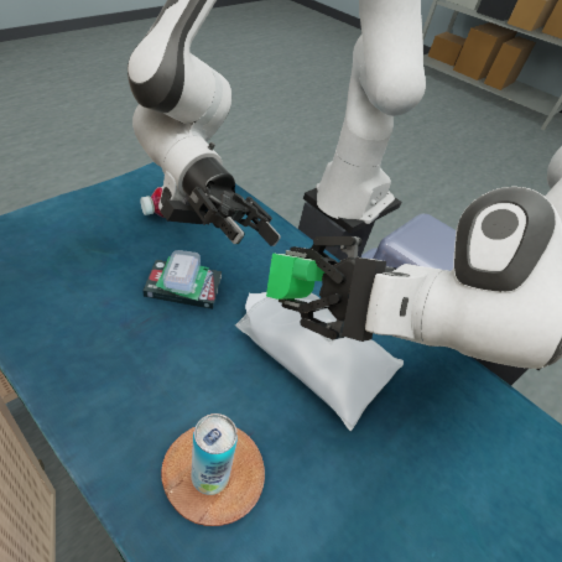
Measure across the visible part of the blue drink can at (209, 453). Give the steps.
True size ~ 5.3 cm
Edge pixels: (192, 452), (233, 456)
Size in the image = sqrt((233 - 192)**2 + (456 - 452)**2) = 41 px
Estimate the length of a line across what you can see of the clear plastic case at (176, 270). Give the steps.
True size ~ 6.4 cm
Edge pixels: (165, 267), (196, 275)
Size in the image = sqrt((196 - 165)**2 + (275 - 267)**2) = 32 px
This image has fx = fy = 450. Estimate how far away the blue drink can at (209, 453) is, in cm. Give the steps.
Distance from the camera = focal length * true size / size in the image = 450 * 5.3 / 41 = 58.2 cm
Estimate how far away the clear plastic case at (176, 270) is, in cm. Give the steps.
Distance from the camera = focal length * true size / size in the image = 450 * 6.4 / 32 = 90.0 cm
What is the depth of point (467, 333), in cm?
45.8
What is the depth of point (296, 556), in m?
0.624
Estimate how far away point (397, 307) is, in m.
0.477
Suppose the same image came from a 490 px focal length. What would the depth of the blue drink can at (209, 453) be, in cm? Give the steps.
Distance from the camera = focal length * true size / size in the image = 490 * 5.3 / 41 = 63.3 cm
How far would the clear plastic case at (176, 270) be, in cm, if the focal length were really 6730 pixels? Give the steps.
Distance from the camera = focal length * true size / size in the image = 6730 * 6.4 / 32 = 1346.0 cm
